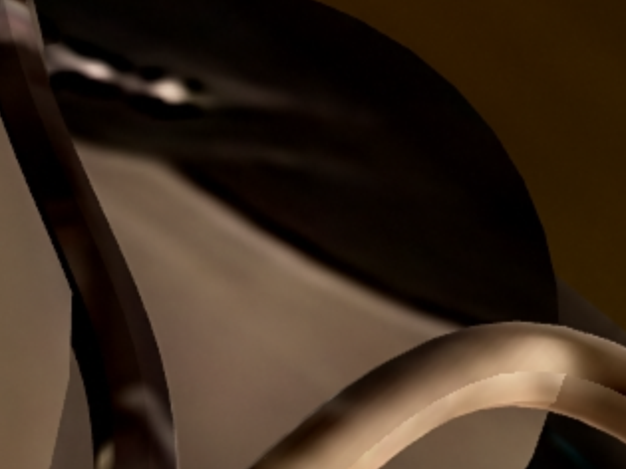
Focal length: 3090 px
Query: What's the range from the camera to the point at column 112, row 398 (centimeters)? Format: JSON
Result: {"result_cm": 31.1}
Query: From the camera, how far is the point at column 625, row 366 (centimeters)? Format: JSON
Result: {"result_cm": 32.3}
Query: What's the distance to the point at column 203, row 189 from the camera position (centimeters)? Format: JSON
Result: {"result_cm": 36.6}
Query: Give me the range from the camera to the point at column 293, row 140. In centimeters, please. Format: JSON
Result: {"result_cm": 37.6}
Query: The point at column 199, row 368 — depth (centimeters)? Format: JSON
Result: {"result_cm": 34.8}
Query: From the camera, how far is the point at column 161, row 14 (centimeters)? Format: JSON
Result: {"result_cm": 38.3}
